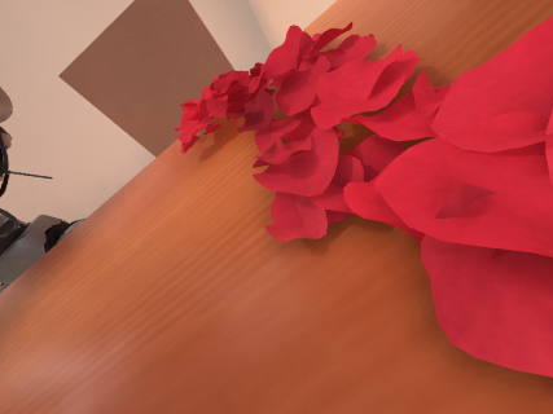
The estimated distance from the surface at 530,324 to the surface at 403,56 is 12.0 centimeters.
Measured from the camera, the red petal at 325,109 is 9.6 centimeters away.
The range from the camera to the surface at 0,217 is 40.3 centimeters.
From the lens, the surface at 403,56 is about 9.9 centimeters away.
The surface at 426,110 lies at roughly 7.1 centimeters from the camera.
